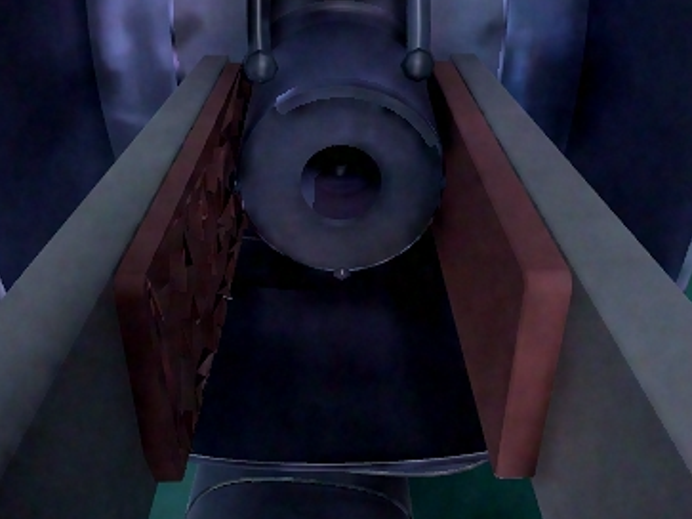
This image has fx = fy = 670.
please estimate depth for the spot at <279, 56>
85 mm
Check whether the spot at <496, 147> lies at a greater depth than the spot at <500, 481>.
nope
In this image, which is closer: the spot at <658, 178> or the spot at <254, 514>?
the spot at <658, 178>
the camera and the spot at <100, 31> less than 43 mm apart?
nope
